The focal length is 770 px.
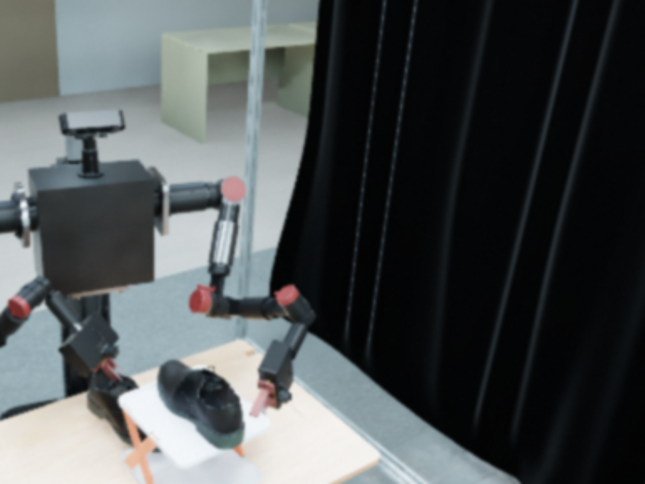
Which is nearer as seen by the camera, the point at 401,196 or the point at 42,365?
the point at 401,196

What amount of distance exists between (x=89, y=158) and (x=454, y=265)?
1401 millimetres

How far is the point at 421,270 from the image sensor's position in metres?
2.98

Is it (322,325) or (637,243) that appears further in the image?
(322,325)

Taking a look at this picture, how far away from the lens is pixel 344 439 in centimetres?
189.0

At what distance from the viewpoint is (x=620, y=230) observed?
7.474ft

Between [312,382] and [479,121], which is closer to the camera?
[479,121]

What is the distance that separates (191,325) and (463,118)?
1.67 metres

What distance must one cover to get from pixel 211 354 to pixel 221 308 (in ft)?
0.69

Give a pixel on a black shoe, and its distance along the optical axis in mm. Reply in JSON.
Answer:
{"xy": [175, 387], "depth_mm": 1634}

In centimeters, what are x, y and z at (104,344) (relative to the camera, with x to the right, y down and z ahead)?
(-52.6, 24.7, 182.8)

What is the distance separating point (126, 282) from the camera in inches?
79.74

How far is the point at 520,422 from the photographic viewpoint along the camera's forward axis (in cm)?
275.8

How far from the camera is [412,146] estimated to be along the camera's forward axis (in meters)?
2.84

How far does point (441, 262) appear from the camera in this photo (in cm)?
285.8

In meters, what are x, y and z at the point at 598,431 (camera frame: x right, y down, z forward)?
(0.818, 0.564, 2.385)

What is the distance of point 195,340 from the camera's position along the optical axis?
351.3cm

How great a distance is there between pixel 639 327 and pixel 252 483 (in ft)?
3.84
